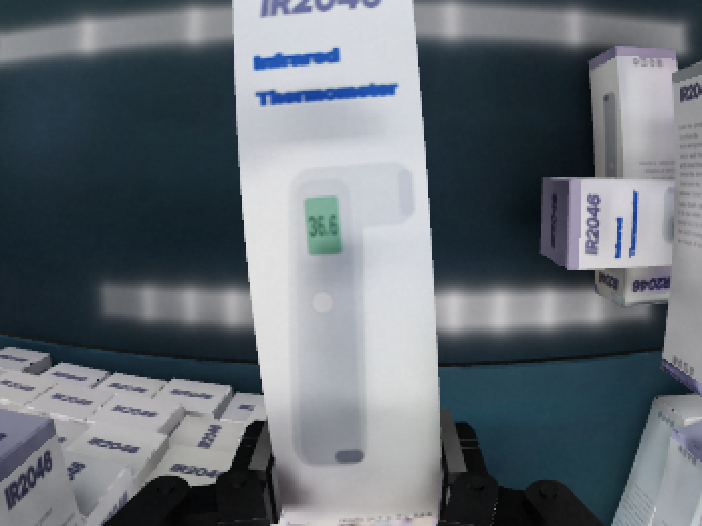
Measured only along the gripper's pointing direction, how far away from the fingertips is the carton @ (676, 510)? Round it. 0.09 m from the fingertips.
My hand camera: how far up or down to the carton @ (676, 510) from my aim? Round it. Should be 0.16 m down.
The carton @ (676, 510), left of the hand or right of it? My answer: right.
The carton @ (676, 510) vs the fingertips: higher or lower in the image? In the image, the carton @ (676, 510) appears lower than the fingertips.
